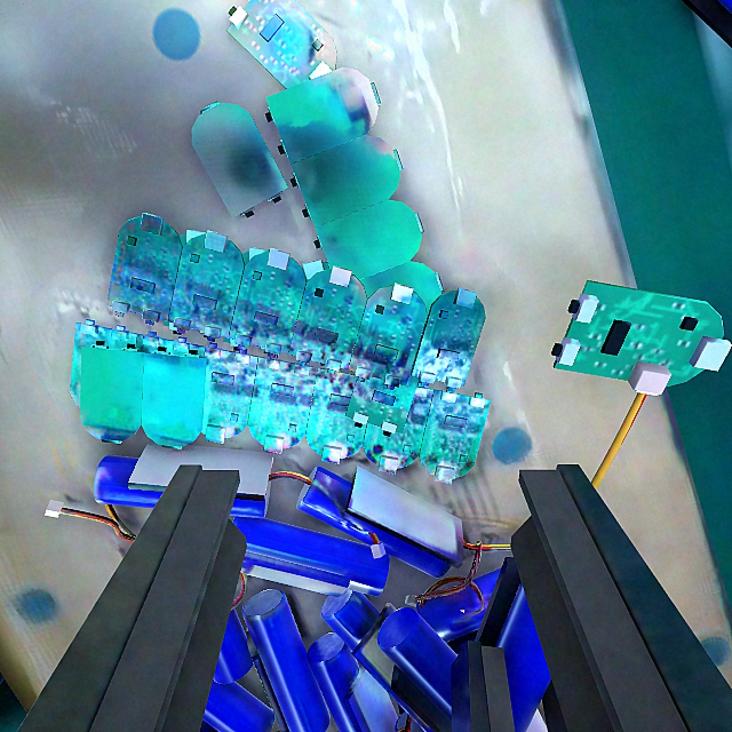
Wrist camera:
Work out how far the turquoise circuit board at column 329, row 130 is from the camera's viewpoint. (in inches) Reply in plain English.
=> The distance from the camera to the turquoise circuit board at column 329, row 130 is 8.9 in.
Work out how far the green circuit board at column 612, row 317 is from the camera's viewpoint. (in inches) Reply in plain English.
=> The distance from the camera to the green circuit board at column 612, row 317 is 5.8 in.
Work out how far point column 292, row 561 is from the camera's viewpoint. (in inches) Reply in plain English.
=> The distance from the camera to point column 292, row 561 is 9.9 in.
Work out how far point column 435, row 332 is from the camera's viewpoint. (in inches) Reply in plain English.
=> The distance from the camera to point column 435, row 332 is 9.6 in.
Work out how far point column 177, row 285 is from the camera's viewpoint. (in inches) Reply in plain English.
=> The distance from the camera to point column 177, row 285 is 9.4 in.
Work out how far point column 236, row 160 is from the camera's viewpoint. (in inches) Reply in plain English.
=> The distance from the camera to point column 236, row 160 is 9.0 in.
